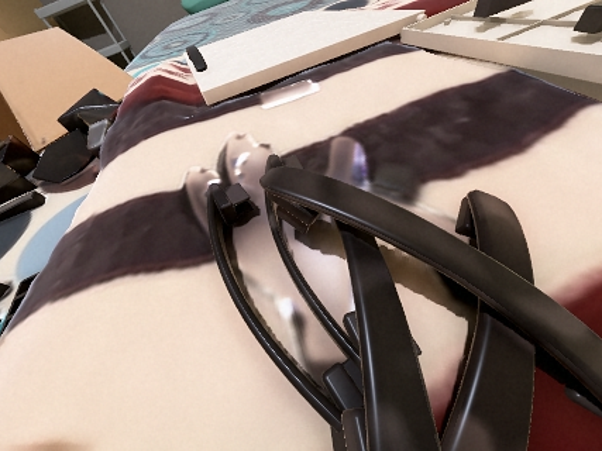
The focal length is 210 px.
The estimated depth of the white flat panel at (323, 30) from the camera is 26 centimetres.
The distance separating the surface at (106, 341) and the surface at (420, 79) is roughly 23 centimetres.
The depth of the surface at (106, 341) is 7 centimetres.
The camera depth at the surface at (426, 86) is 15 centimetres.
The estimated distance from the surface at (430, 179) to the white flat panel at (323, 30) is 27 centimetres.
In this image, the depth of the surface at (160, 300) is roughly 8 centimetres.
The surface at (160, 300) lies at a distance from the surface at (355, 148) of about 13 centimetres.
